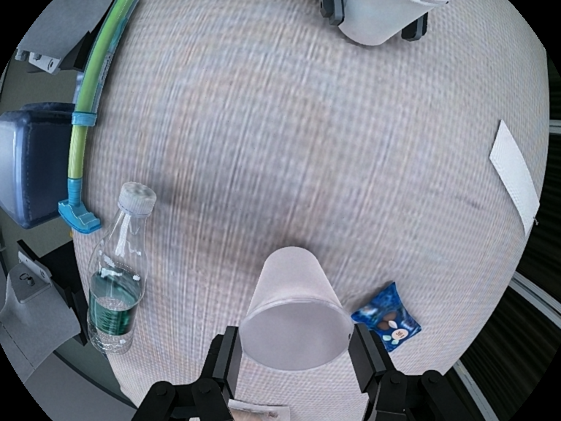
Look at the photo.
Specify the displacement of the fingertips to the white paper strip @ (502, 148), resolved along the gripper's left-right, up-down and forward-back axes. (Unit: centimeters) Reply in plain English. -> To land the fingertips on the white paper strip @ (502, 148), translate the gripper 26.5 centimeters to the right, 13.3 centimeters up and 8.4 centimeters forward.
Sideways distance, fingertips to the clear plastic bottle @ (111, 299), in centimeters? Reply in plain English. -> Taken left-right from the claw, the clear plastic bottle @ (111, 299) is located 16.1 centimeters to the left.
What's the remaining forward stroke to the clear plastic bottle @ (111, 299), in centimeters? Reply in plain English. -> In the pointing direction, the distance still to close between the jaws and the clear plastic bottle @ (111, 299) is 2.9 centimeters.
